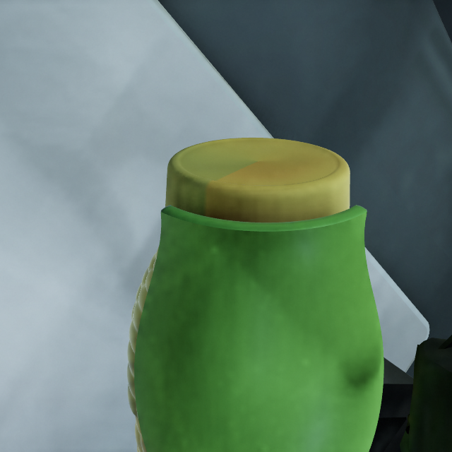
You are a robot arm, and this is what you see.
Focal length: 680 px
Prompt: sideways offset the surface at 68,22 vs gripper
In centimetres, please.
Response: 3.7 to the left

Prompt: Robot, is the surface at 349,27 under 30 cm from your finger tips? True or false?
Response: True

Prompt: sideways move needed to align with the surface at 164,8 in centimetres?
Response: 1.1 to the left

